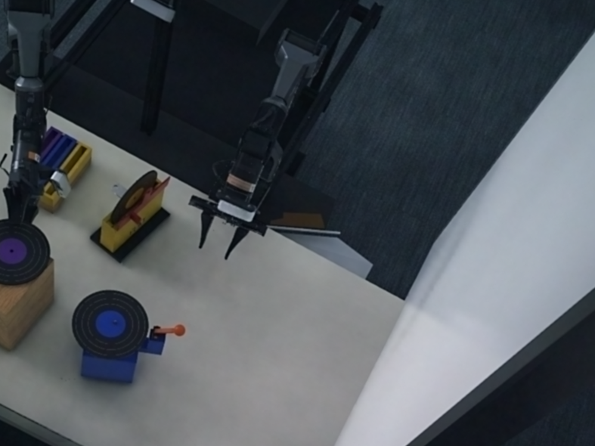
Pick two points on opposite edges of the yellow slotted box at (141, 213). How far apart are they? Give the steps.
Actual size: about 19.0 cm
Edge pixels: (103, 249), (164, 192)
Size in pixels = sqrt((164 - 103)^2 + (249 - 192)^2) = 83 px
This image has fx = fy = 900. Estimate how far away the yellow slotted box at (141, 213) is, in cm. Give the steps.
Distance = focal length * actual size / size in pixels = 900 * 19.0 / 83 = 206.0 cm
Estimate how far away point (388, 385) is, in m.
1.694
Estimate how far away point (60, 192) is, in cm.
187.6
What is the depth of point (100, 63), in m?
2.268
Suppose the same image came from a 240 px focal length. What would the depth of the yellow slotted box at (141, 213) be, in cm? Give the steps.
Distance = focal length * actual size / size in pixels = 240 * 19.0 / 83 = 54.9 cm
